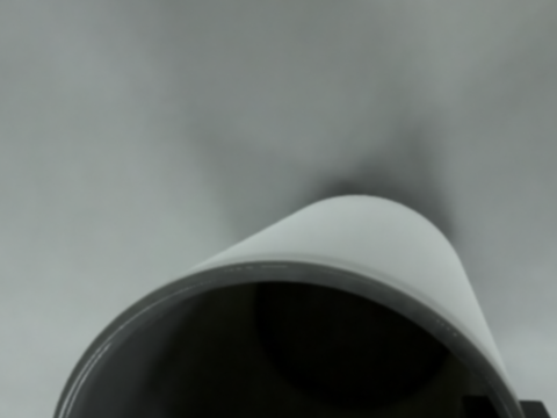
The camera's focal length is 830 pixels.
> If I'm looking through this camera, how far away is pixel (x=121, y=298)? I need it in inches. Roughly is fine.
11
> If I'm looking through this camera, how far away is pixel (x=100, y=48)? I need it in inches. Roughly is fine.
11
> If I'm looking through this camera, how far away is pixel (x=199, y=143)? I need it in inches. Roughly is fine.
11
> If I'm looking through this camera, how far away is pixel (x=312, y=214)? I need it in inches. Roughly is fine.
8
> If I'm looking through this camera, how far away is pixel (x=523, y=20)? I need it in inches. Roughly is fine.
10
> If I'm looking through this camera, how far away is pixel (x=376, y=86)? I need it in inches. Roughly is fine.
10
